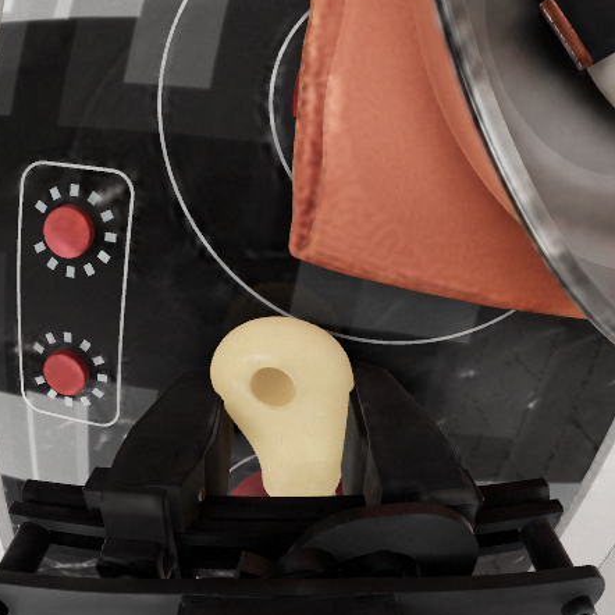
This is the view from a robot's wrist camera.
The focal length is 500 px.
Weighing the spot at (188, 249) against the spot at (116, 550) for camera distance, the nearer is the spot at (116, 550).
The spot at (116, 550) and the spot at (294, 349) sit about 49 millimeters from each other.
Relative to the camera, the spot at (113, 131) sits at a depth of 96 millimeters.
